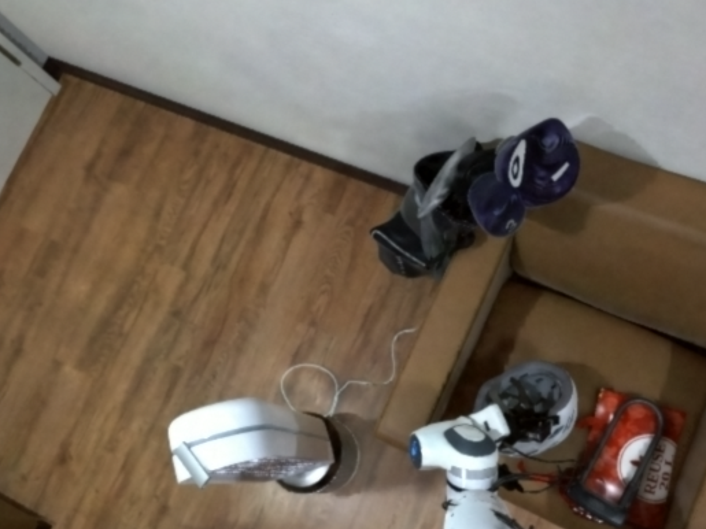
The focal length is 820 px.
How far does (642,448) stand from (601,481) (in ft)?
0.401

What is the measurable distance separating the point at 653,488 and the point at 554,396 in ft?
0.993

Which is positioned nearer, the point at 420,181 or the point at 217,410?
the point at 217,410

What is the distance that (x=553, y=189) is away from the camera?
1463mm

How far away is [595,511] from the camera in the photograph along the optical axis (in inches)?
71.53

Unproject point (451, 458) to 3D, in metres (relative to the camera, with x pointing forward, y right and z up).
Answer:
(1.537, 0.186, -0.365)

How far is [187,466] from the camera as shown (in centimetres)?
149.9

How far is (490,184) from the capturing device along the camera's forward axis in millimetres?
1570

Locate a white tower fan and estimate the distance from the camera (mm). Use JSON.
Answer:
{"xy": [273, 454], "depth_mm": 1547}

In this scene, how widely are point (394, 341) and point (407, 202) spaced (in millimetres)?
592

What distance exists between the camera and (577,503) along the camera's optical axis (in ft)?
6.002

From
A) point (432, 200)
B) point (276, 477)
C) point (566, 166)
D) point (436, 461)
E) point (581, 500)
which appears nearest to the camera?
point (566, 166)

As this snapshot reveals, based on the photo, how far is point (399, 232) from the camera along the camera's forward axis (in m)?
2.245

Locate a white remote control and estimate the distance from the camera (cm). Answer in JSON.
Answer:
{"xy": [196, 474], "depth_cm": 148.4}

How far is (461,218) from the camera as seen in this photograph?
1.861 m

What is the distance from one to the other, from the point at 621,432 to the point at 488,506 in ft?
2.403

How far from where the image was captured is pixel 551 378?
73.56 inches

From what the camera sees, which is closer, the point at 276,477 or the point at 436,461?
the point at 436,461

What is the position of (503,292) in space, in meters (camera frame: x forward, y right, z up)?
(2.093, 0.387, -0.072)
